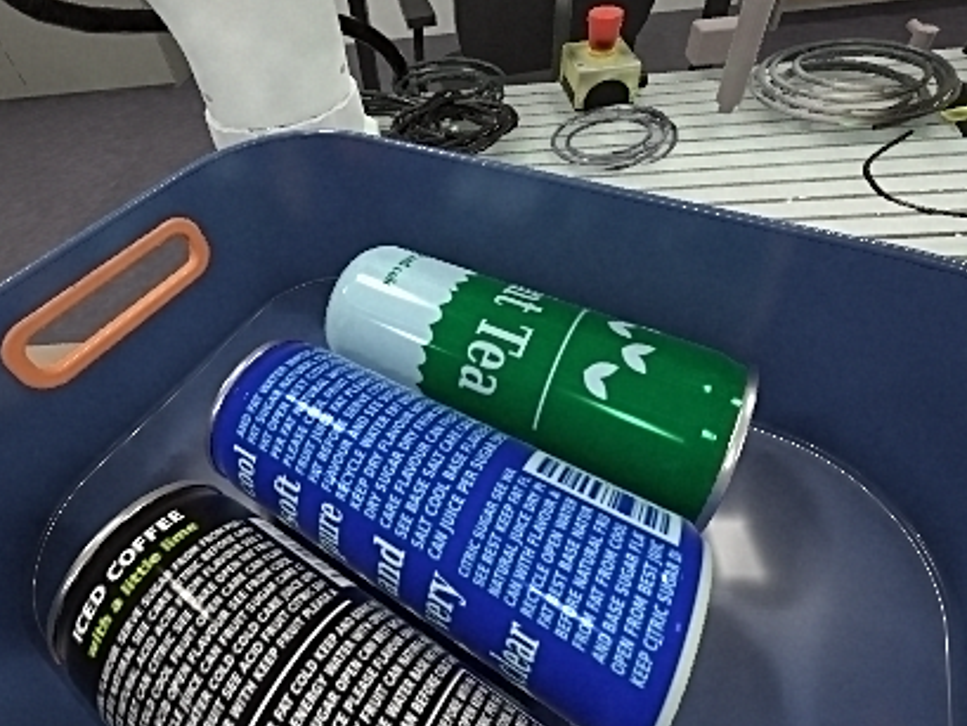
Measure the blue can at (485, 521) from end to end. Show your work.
Real span: about 13.3 cm
Edge pixels: (248, 355), (692, 666)
Span in the image = sqrt((692 - 248)^2 + (666 - 355)^2) = 542 px
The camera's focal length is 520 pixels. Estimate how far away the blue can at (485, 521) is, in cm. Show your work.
Distance from the camera = focal length * real span / span in the image = 520 * 13.3 / 542 = 12.8 cm
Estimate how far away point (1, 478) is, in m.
0.173
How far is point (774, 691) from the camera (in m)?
0.132
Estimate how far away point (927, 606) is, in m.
0.141
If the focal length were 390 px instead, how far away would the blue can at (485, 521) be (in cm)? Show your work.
Distance from the camera = focal length * real span / span in the image = 390 * 13.3 / 542 = 9.6 cm
